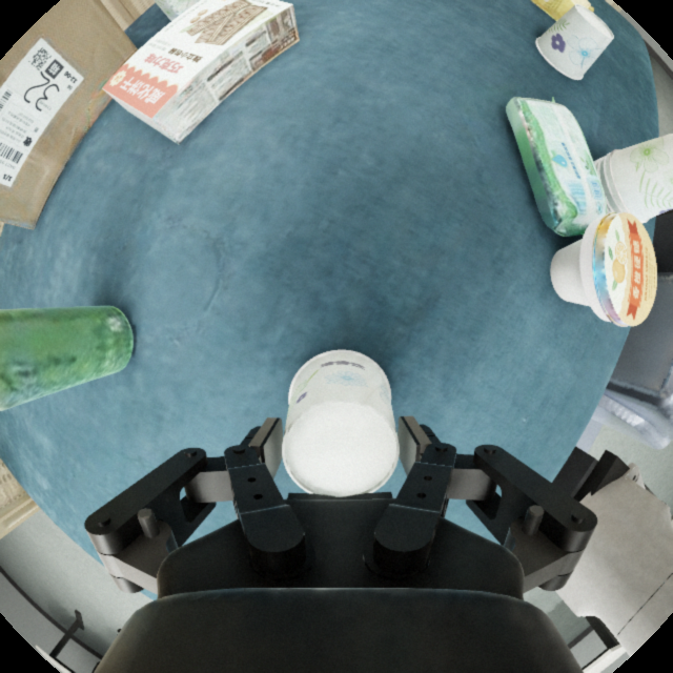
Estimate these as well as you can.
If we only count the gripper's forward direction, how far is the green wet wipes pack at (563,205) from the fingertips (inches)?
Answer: Around 1.4 in.
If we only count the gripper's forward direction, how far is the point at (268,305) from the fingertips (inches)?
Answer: Around 2.4 in.
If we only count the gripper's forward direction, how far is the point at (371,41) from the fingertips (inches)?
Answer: Around 2.4 in.
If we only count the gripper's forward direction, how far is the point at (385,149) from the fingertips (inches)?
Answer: Around 2.4 in.
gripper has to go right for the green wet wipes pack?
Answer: Yes.
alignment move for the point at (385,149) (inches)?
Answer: Right 1.3 in, up 7.3 in.
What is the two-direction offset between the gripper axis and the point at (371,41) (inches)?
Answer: Right 1.2 in, up 12.5 in.
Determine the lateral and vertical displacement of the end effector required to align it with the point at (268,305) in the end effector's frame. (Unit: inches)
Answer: Left 2.0 in, up 2.6 in.
